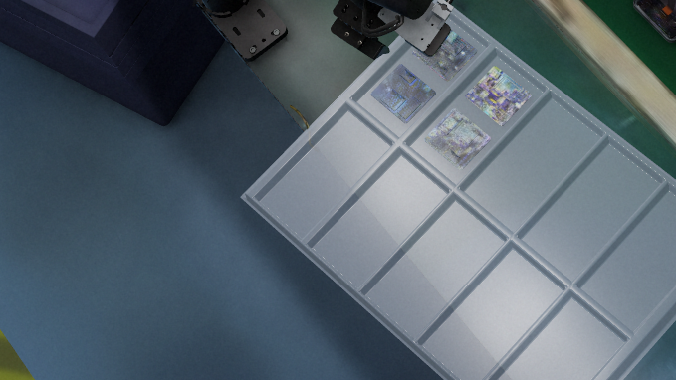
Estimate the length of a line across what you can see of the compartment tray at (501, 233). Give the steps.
Physical size ≈ 51.2 cm
Edge pixels: (347, 88), (646, 353)
Size in the image = sqrt((646 - 347)^2 + (353 - 88)^2) = 400 px
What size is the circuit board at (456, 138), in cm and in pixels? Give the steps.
Physical size ≈ 6.6 cm
Edge pixels: (438, 123), (476, 155)
Size in the image = sqrt((476 - 438)^2 + (155 - 123)^2) = 50 px
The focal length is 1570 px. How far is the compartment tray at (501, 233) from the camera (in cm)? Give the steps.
Distance from the camera = focal length * physical size / size in the image = 1570 * 51.2 / 400 = 201.0 cm
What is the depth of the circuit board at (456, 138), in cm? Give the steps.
Distance from the camera = focal length * physical size / size in the image = 1570 * 6.6 / 50 = 207.2 cm
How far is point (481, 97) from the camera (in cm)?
199.6
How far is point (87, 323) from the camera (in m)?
2.841
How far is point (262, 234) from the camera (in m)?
2.863
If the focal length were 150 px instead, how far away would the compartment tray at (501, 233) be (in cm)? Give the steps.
Distance from the camera = focal length * physical size / size in the image = 150 * 51.2 / 400 = 19.2 cm
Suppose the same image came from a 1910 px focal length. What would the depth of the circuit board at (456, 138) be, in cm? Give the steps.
Distance from the camera = focal length * physical size / size in the image = 1910 * 6.6 / 50 = 252.1 cm
